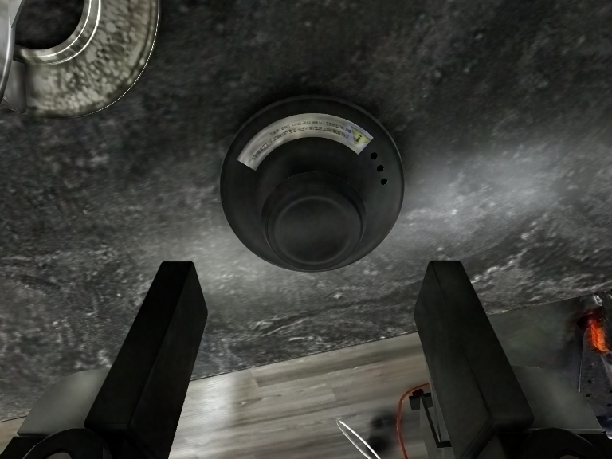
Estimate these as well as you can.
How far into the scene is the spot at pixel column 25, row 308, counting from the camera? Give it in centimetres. 19.8cm.
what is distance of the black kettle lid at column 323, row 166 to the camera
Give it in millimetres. Approximately 139mm.
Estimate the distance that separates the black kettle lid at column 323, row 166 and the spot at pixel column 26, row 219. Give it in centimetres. About 15.0cm apart.
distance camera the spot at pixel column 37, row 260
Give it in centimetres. Somewhere near 18.3cm.
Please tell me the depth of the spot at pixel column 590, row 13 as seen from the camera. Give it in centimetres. Estimated at 13.2cm.
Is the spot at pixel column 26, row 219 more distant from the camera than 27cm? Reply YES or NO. NO
